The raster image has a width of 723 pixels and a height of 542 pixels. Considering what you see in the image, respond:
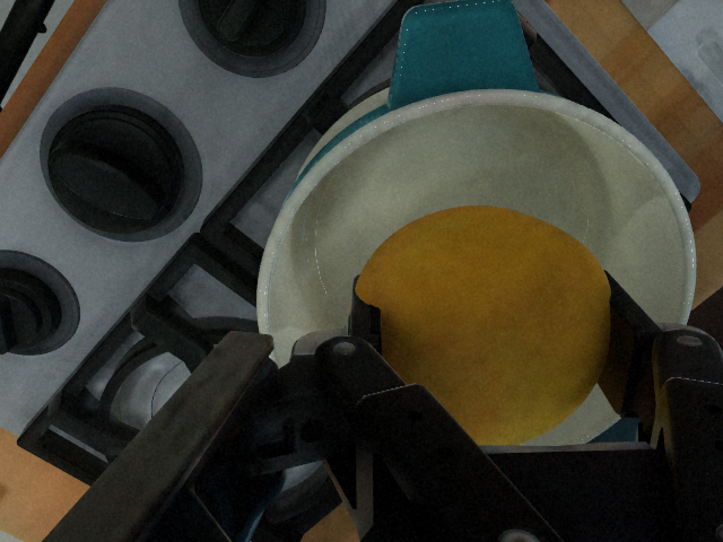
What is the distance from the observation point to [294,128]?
22.2 centimetres

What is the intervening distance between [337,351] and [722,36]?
0.213 m

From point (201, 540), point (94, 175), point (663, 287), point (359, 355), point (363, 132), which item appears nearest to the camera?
point (201, 540)

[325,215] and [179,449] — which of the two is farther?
[325,215]

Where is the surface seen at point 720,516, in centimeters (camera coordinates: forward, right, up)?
(7.3, 4.3, -2.9)

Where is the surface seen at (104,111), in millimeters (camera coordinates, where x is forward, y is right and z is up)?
(218, -90, 56)

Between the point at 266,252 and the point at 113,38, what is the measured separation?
0.112m

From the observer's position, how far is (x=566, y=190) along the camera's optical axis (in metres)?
0.217

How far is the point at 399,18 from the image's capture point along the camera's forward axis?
0.206m

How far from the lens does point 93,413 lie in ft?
0.892

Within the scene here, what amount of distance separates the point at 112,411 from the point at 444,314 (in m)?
0.201

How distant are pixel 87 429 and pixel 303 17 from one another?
19.1 centimetres

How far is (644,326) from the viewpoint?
5.10 inches

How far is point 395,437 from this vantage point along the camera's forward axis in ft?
0.286

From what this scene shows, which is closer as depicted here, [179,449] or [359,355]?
[179,449]

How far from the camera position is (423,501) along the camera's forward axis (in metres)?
0.079

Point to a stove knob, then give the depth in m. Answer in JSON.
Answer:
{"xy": [105, 148], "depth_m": 0.221}

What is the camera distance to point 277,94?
0.743ft
